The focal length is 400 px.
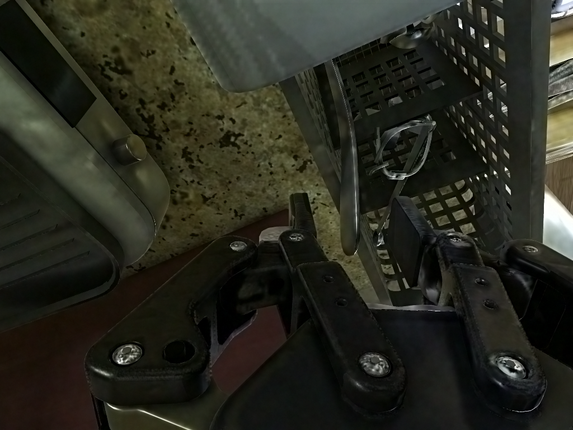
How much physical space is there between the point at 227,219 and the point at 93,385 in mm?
317

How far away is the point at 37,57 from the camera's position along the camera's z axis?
8.74 inches

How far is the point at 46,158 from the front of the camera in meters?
0.239

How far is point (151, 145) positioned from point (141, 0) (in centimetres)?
11.1

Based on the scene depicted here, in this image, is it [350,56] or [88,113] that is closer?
[88,113]

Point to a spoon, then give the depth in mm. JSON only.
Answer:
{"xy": [417, 35], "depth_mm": 232}

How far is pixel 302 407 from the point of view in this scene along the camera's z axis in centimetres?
7.1

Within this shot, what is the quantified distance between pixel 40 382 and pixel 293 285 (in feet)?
1.305

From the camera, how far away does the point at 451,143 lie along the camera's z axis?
27.3cm

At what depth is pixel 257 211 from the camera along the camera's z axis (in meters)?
0.387

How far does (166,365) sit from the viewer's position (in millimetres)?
76

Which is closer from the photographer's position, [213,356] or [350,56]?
[213,356]

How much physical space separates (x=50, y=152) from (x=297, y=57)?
22.5 cm

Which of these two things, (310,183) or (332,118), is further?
(310,183)

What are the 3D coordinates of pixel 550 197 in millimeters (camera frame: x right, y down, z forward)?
(341, -23, 511)

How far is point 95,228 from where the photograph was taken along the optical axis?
267mm

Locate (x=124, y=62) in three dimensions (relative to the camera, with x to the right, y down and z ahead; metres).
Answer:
(-0.115, -0.108, 0.282)

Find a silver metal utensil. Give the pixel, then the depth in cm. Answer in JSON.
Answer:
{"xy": [391, 139], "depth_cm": 23.9}

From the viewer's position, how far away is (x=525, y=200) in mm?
207
